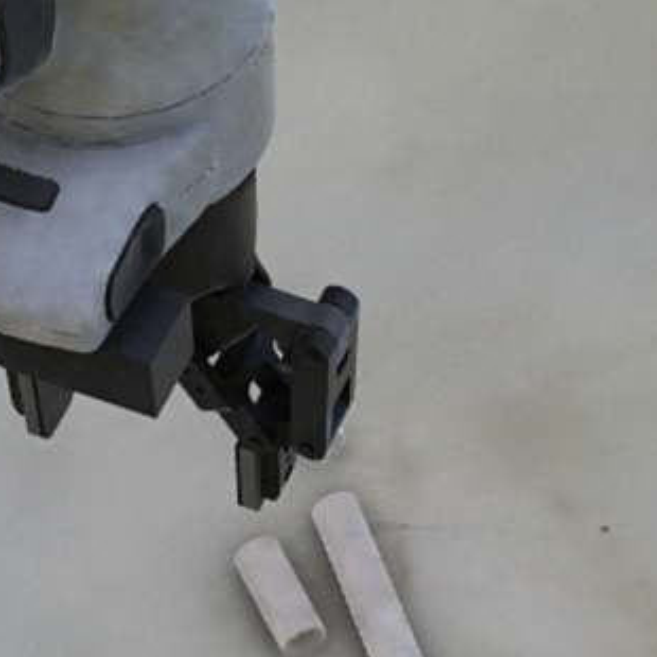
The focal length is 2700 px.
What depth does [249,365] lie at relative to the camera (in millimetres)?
841

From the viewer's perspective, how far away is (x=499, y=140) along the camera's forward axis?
4.111 ft

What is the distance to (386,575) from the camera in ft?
3.561

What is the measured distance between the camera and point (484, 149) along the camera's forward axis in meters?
1.250

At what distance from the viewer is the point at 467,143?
1252 mm

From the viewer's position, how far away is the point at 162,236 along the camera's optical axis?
72.5cm

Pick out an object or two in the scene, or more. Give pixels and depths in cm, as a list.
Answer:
- short white pipe segment (293, 611): 107.1 cm
- long white pipe (380, 622): 106.6 cm

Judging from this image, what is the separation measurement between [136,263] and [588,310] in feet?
1.631

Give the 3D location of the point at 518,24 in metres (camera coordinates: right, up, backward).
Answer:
(0.091, 0.146, -1.300)

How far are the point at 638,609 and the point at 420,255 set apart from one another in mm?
206

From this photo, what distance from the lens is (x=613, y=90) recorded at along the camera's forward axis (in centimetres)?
127.3

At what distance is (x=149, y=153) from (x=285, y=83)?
1.863 feet

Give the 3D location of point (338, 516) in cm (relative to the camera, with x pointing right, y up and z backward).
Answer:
(0.4, -7.6, -109.8)

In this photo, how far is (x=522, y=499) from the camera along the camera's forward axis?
1127 mm
